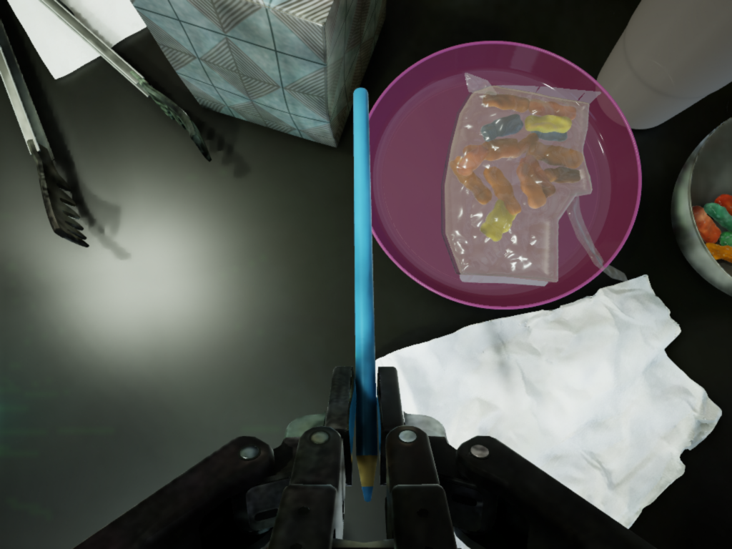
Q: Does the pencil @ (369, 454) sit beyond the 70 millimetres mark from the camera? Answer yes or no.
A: Yes.
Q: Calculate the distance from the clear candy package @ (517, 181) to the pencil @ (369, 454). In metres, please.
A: Roughly 0.218 metres in a straight line.
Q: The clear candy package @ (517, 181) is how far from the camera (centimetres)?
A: 30.5 centimetres, roughly.
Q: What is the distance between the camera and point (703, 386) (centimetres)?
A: It's roughly 30.2 centimetres from the lens.
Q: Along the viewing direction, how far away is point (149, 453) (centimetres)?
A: Depth: 30.4 centimetres.
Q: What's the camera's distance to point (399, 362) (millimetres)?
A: It's 287 millimetres away.
